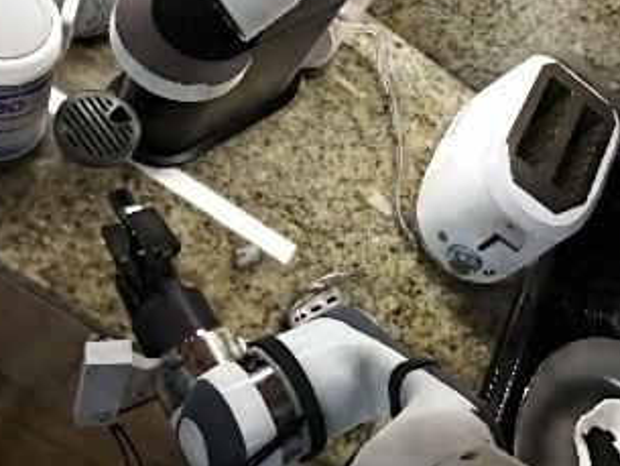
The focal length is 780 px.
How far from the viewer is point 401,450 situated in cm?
42.0

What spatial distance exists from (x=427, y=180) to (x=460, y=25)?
0.786 feet

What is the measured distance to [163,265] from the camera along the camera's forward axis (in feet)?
2.41

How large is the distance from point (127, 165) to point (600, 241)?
2.206ft

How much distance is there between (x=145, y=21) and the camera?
75.0 cm

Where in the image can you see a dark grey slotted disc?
(96, 133)

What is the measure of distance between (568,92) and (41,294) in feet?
2.25

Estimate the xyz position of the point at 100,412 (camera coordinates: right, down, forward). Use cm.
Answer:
(-18.7, 16.1, 73.8)

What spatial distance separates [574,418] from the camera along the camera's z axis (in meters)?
0.97

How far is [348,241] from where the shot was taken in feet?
3.35

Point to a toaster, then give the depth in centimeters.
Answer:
(517, 186), 90.3 centimeters

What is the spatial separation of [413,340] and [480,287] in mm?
137

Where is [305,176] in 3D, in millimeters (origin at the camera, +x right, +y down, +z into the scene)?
(-2, -76, 1028)

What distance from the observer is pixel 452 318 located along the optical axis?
1.04 meters

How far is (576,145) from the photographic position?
1.02m

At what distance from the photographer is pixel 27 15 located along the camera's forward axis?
0.73 meters

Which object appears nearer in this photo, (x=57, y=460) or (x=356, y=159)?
(x=356, y=159)

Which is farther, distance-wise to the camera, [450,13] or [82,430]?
[82,430]
